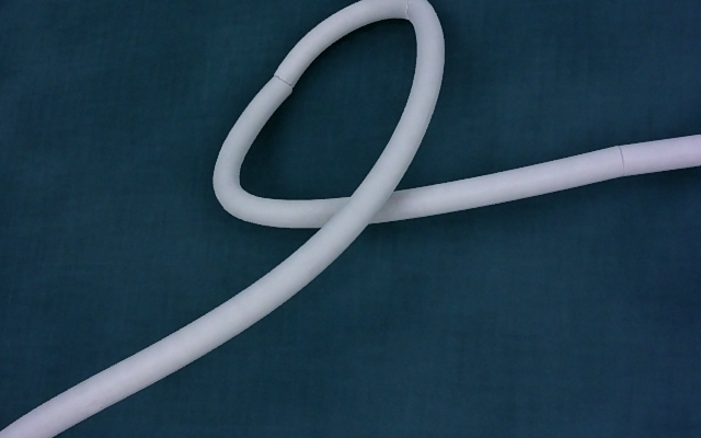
The segment joining the white steamer power cord at (326,241) and the spot at (242,339) has a length of 6.7cm.
Along the camera's viewing axis, the spot at (242,339) is 24.8cm out.
The distance from the camera to the white steamer power cord at (326,241) is 19.0cm.
The spot at (654,275) has a depth from the camera of 22.0cm.
The camera is separated from the spot at (372,198) by 19.6cm.
The depth of the spot at (215,66) is 27.1cm.
From the viewpoint of this photo, the spot at (642,365) is 21.6cm away.
The scene depth at the spot at (117,156) is 27.4cm.
